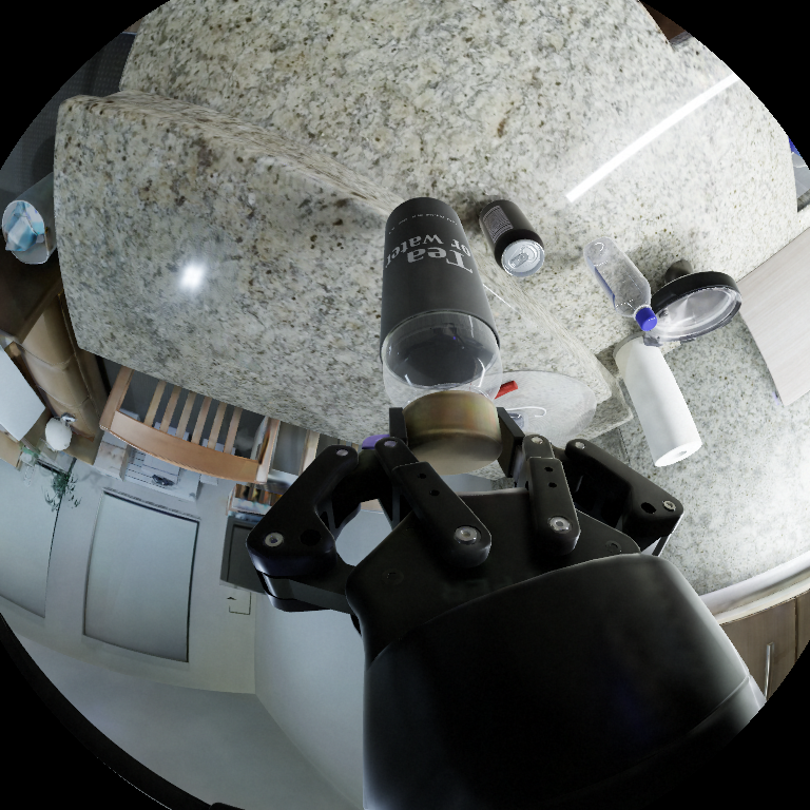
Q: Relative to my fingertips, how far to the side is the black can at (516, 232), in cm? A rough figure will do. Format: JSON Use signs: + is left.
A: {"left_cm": -12}
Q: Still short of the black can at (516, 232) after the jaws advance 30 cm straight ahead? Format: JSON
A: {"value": false}
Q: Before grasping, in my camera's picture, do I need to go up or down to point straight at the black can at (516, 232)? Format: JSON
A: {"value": "up"}
